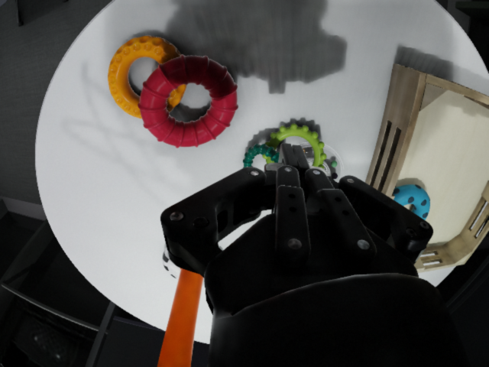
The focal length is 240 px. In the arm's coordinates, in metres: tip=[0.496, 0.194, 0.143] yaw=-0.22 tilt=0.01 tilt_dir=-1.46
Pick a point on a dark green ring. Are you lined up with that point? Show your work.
Dark green ring: at (270, 151)
Spot straight below the gripper: (278, 114)
Error right in the picture ≈ -0.008 m
Error up in the picture ≈ -0.028 m
Picture right, in the arm's axes = (cos(yaw), sin(yaw)) = (cos(-0.22), sin(-0.22)) = (0.976, -0.218)
Picture up, in the arm's axes = (-sin(yaw), cos(yaw)) = (0.218, 0.976)
Move = error right * picture right + error up * picture up = -0.008 * (0.976, -0.218) + (-0.028) * (0.218, 0.976) = (-0.014, -0.026) m
New position = tip + move = (0.496, 0.194) + (-0.014, -0.026) = (0.482, 0.168) m
Length of the move = sqrt((-0.014)^2 + (-0.026)^2) = 0.030 m
Lined up (within 0.02 m)? 0.030 >= 0.02, so no
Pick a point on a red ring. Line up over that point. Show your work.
Red ring: at (219, 75)
Spot straight below the gripper: (278, 114)
Error right in the picture ≈ -0.058 m
Error up in the picture ≈ 0.044 m
Picture right, in the arm's axes = (cos(yaw), sin(yaw)) = (cos(-0.22), sin(-0.22)) = (0.976, -0.218)
Picture up, in the arm's axes = (-sin(yaw), cos(yaw)) = (0.218, 0.976)
Move = error right * picture right + error up * picture up = -0.058 * (0.976, -0.218) + 0.044 * (0.218, 0.976) = (-0.047, 0.056) m
New position = tip + move = (0.496, 0.194) + (-0.047, 0.056) = (0.449, 0.250) m
Length of the move = sqrt((-0.047)^2 + 0.056^2) = 0.073 m
Lined up already (within 0.02 m)? 0.073 >= 0.02, so no
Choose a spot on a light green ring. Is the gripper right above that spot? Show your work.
Light green ring: at (297, 132)
Spot straight below the gripper: (278, 114)
Error right in the picture ≈ 0.020 m
Error up in the picture ≈ -0.012 m
Picture right, in the arm's axes = (cos(yaw), sin(yaw)) = (cos(-0.22), sin(-0.22)) = (0.976, -0.218)
Picture up, in the arm's axes = (-sin(yaw), cos(yaw)) = (0.218, 0.976)
Move = error right * picture right + error up * picture up = 0.020 * (0.976, -0.218) + (-0.012) * (0.218, 0.976) = (0.017, -0.016) m
New position = tip + move = (0.496, 0.194) + (0.017, -0.016) = (0.513, 0.178) m
Length of the move = sqrt(0.017^2 + (-0.016)^2) = 0.023 m
Lined up (within 0.02 m)? 0.023 >= 0.02, so no
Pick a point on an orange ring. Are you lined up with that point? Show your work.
Orange ring: at (148, 48)
Spot straight below the gripper: (278, 114)
Error right in the picture ≈ -0.128 m
Error up in the picture ≈ 0.070 m
Picture right, in the arm's axes = (cos(yaw), sin(yaw)) = (cos(-0.22), sin(-0.22)) = (0.976, -0.218)
Picture up, in the arm's axes = (-sin(yaw), cos(yaw)) = (0.218, 0.976)
Move = error right * picture right + error up * picture up = -0.128 * (0.976, -0.218) + 0.070 * (0.218, 0.976) = (-0.110, 0.096) m
New position = tip + move = (0.496, 0.194) + (-0.110, 0.096) = (0.386, 0.290) m
Length of the move = sqrt((-0.110)^2 + 0.096^2) = 0.146 m
Lined up (within 0.02 m)? 0.146 >= 0.02, so no
